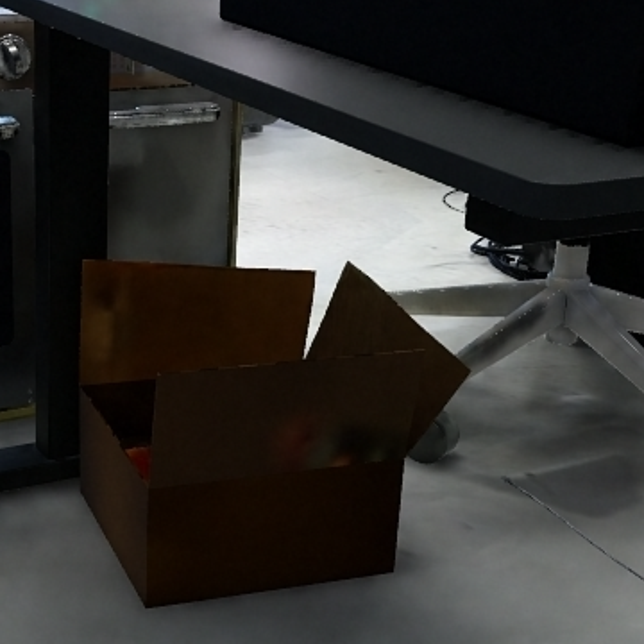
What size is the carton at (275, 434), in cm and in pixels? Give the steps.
True span ≈ 42.4 cm
Edges: (79, 433), (422, 436)
Span in the image = √((422 − 79)² + (436 − 433)²) = 343 px
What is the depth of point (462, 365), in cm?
163.7
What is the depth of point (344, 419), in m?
1.581
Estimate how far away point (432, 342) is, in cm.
168.6
